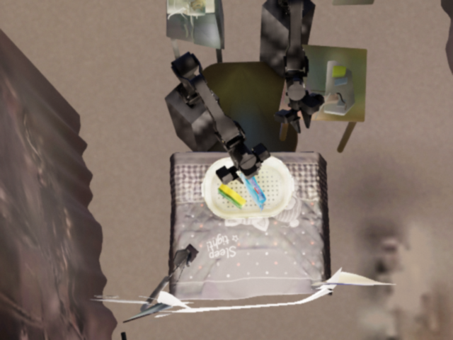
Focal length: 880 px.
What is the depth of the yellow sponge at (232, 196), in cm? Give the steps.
True size ≈ 10.6 cm
Edge pixels: (219, 187), (244, 205)
Size in the image = √((244 − 219)² + (205 − 187)²) = 31 px
Distance = focal length × true size ÷ size in the image = 880 × 10.6 ÷ 31 = 300.9 cm
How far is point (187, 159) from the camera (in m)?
3.12
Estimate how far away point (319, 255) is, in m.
3.04
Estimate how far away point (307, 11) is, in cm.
322.7
